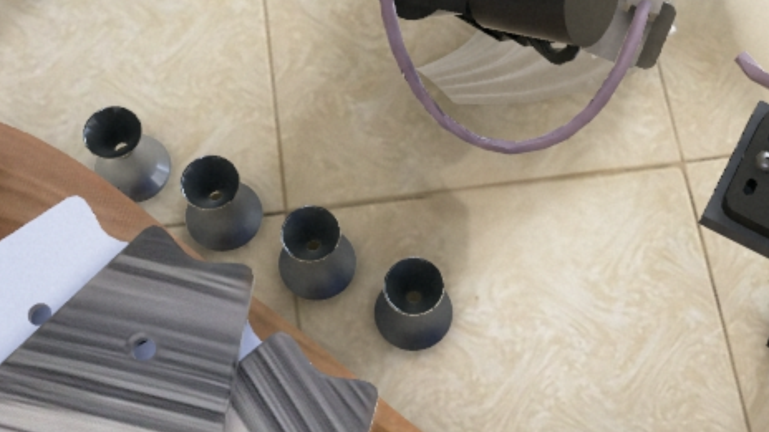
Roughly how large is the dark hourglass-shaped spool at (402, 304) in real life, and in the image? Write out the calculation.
True size ≈ 5.2 cm
Endpoints: (374, 304), (452, 304)
Apparent size = 452 − 374 = 78 px
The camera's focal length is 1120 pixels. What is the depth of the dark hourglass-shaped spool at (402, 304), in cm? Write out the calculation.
Distance from the camera = focal length × true size / apparent size = 1120 × 5.2 / 78 = 74.7 cm
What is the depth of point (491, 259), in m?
0.78
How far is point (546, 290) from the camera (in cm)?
77.8
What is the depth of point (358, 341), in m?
0.76
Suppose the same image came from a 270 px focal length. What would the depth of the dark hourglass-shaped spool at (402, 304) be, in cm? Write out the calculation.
Distance from the camera = focal length × true size / apparent size = 270 × 5.2 / 78 = 18.0 cm
